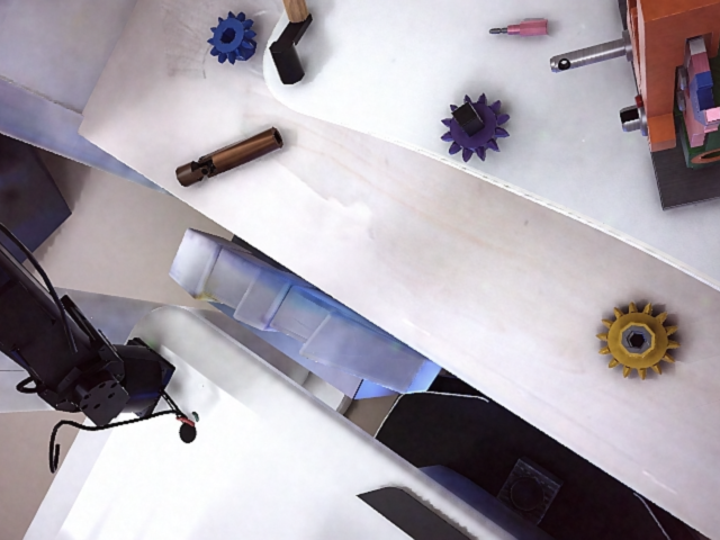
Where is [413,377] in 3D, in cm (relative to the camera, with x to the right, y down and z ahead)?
(6.2, 12.6, 87.1)

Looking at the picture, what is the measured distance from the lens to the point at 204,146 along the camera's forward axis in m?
0.726

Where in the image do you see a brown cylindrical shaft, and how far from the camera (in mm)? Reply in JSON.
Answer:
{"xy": [243, 152], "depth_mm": 685}

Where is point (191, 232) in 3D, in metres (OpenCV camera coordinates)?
(-0.230, -0.052, 1.009)

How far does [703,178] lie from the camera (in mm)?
493

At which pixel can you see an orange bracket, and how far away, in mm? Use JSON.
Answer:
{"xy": [656, 69], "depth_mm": 343}

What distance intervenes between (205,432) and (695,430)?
39.8 centimetres

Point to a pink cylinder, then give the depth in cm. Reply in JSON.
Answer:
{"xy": [534, 26], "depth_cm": 54.7}

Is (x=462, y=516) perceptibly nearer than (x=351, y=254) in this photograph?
Yes

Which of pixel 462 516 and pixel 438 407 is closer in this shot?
pixel 462 516

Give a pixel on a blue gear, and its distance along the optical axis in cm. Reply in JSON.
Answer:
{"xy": [228, 39], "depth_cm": 70.7}

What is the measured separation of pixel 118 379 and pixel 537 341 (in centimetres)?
33.9

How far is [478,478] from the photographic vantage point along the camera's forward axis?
117.7cm

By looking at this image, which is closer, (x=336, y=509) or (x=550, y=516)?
(x=336, y=509)

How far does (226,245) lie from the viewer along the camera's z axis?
3.318 feet

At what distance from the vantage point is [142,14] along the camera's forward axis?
0.775 m

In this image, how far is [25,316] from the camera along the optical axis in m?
0.475

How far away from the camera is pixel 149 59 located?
2.508ft

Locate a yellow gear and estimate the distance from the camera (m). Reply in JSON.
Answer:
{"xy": [637, 322], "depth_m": 0.549}

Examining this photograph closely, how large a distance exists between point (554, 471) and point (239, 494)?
2.123 feet

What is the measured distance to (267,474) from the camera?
0.631 metres

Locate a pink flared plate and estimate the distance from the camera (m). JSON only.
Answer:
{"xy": [698, 66], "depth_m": 0.324}

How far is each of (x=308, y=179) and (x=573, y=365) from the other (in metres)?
0.282
